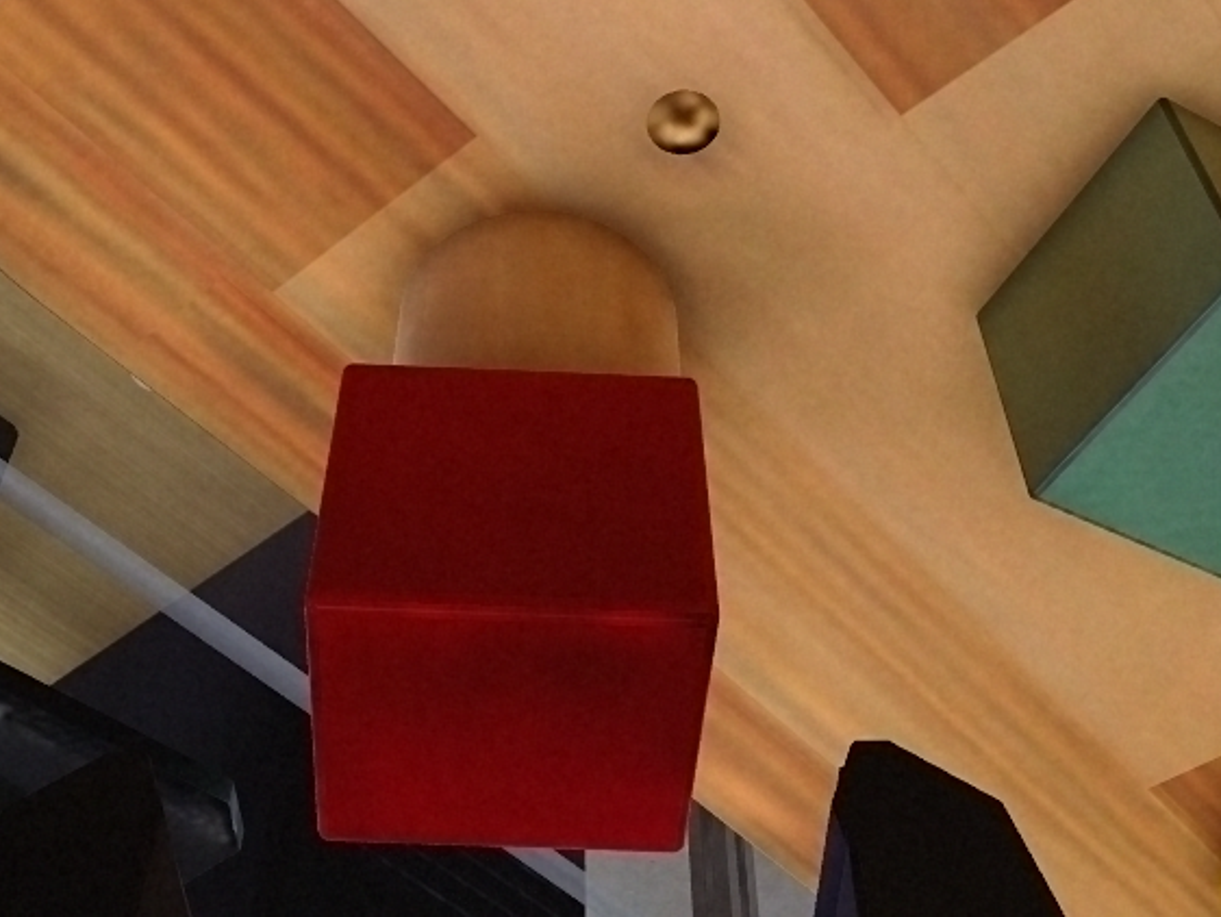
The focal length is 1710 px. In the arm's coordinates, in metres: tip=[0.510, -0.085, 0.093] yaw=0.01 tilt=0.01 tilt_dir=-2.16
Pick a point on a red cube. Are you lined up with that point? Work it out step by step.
Red cube: at (578, 594)
Spot straight below the gripper: (511, 749)
Error right in the image ≈ 0.005 m
Error up in the image ≈ 0.015 m
Image right, in the arm's axes = (cos(yaw), sin(yaw)) = (cos(0.01), sin(0.01)) = (1.000, 0.010)
Image up, in the arm's axes = (-sin(yaw), cos(yaw)) = (-0.010, 1.000)
Move = error right × image right + error up × image up = 0.005 × (1.000, 0.010) + 0.015 × (-0.010, 1.000) = (0.005, 0.015) m
Goal = tip + move = (0.510, -0.085) + (0.005, 0.015) = (0.515, -0.070) m
Distance to move = √(0.005² + 0.015²) = 0.016 m
Lined up (within 0.02 m)? 0.016 < 0.02, so yes
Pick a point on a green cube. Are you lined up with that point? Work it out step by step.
Green cube: at (1219, 409)
Spot straight below the gripper: (511, 749)
Error right in the image ≈ 0.061 m
Error up in the image ≈ 0.009 m
Image right, in the arm's axes = (cos(yaw), sin(yaw)) = (cos(0.01), sin(0.01)) = (1.000, 0.010)
Image up, in the arm's axes = (-sin(yaw), cos(yaw)) = (-0.010, 1.000)
Move = error right × image right + error up × image up = 0.061 × (1.000, 0.010) + 0.009 × (-0.010, 1.000) = (0.061, 0.010) m
Goal = tip + move = (0.510, -0.085) + (0.061, 0.010) = (0.571, -0.075) m
Distance to move = √(0.061² + 0.010²) = 0.062 m
Lined up (within 0.02 m)? 0.062 ≥ 0.02, so no
